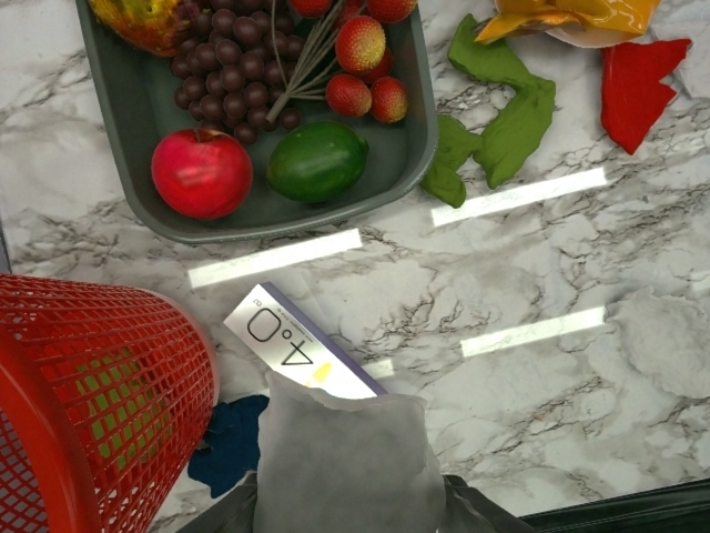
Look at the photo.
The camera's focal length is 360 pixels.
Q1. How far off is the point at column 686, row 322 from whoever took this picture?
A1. 32 centimeters

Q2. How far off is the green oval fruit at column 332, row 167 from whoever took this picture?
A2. 28 centimeters

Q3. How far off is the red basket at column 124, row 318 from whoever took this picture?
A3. 23 centimeters

